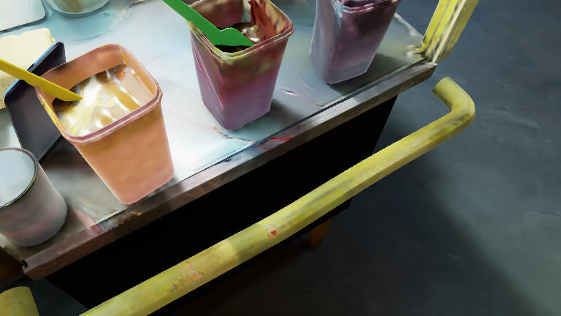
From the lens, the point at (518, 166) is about 1716 mm away.
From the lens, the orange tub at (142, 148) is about 428 mm away.
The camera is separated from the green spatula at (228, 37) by 487 mm.
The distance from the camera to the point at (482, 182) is 1659 mm.
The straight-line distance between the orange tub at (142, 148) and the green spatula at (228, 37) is 162 mm.
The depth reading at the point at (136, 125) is 396 mm.
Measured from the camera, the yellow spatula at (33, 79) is 381 mm away.
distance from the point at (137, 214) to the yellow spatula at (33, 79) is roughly 181 mm
